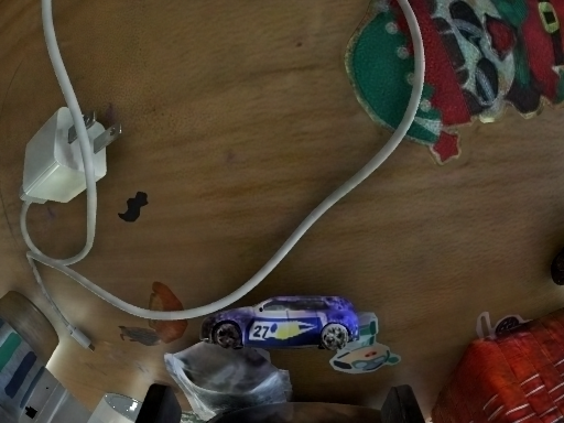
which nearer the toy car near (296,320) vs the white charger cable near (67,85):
white charger cable
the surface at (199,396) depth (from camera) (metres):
0.134
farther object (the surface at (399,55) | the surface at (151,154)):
surface at (151,154)
